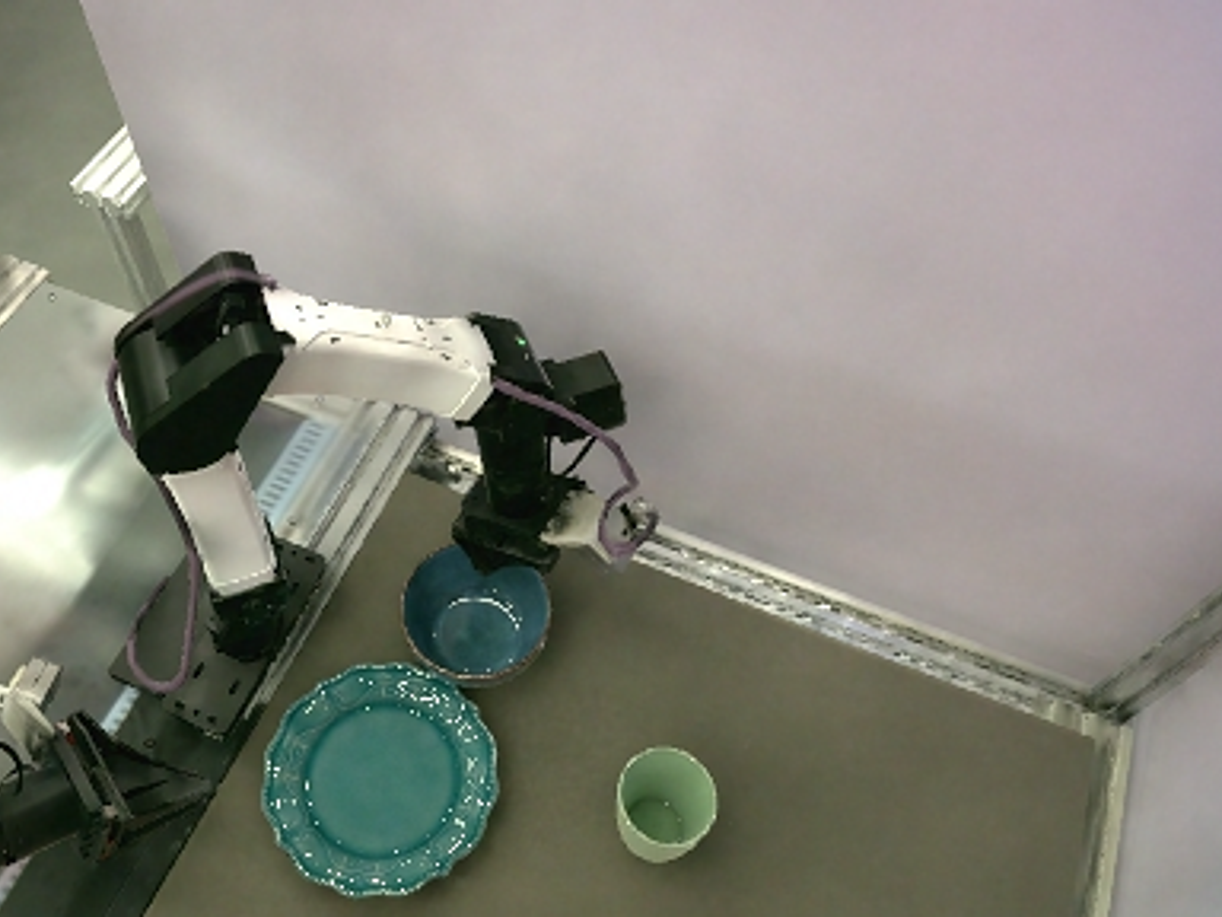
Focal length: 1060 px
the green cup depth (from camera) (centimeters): 91.4
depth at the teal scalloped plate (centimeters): 94.9
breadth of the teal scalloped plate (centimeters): 20.6
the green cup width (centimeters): 9.0
